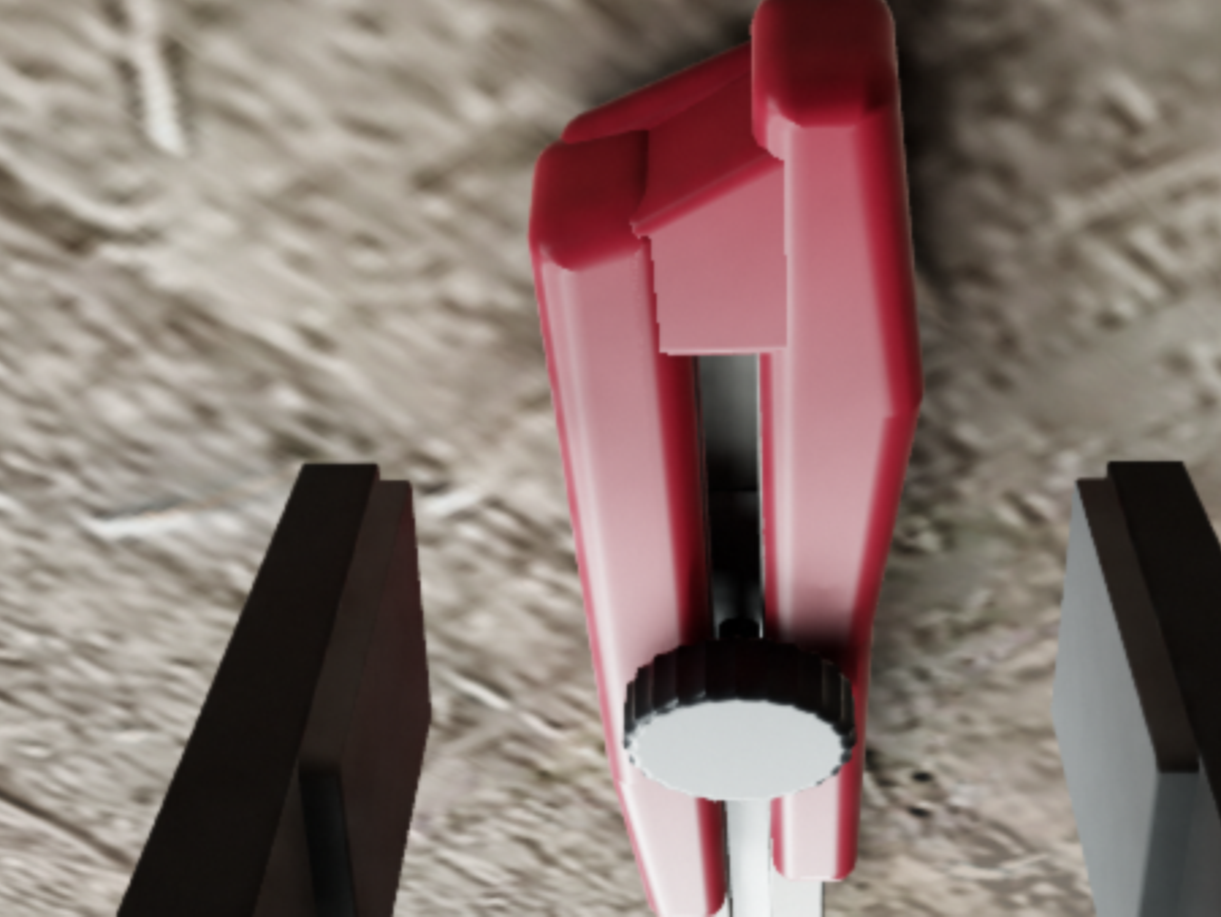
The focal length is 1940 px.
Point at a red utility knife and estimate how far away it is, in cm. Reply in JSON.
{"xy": [723, 269], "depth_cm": 16.0}
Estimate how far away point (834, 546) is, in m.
0.189
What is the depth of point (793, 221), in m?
0.155
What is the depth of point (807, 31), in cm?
14.9
